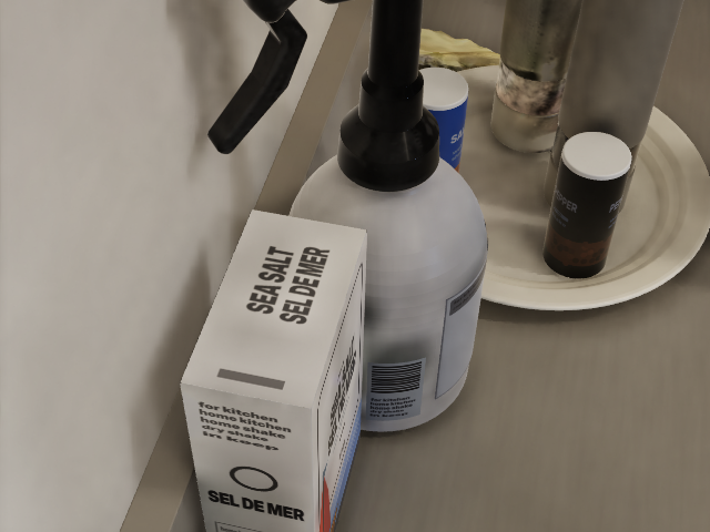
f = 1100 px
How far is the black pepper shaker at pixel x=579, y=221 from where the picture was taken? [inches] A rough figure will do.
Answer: 25 inches
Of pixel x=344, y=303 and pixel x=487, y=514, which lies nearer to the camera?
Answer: Pixel x=344, y=303
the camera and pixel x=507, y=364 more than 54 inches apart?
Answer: No
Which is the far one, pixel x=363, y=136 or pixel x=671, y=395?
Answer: Pixel x=671, y=395
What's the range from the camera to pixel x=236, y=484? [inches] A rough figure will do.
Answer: 19 inches
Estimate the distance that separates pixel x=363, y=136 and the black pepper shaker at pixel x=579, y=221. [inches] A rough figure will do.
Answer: 8 inches
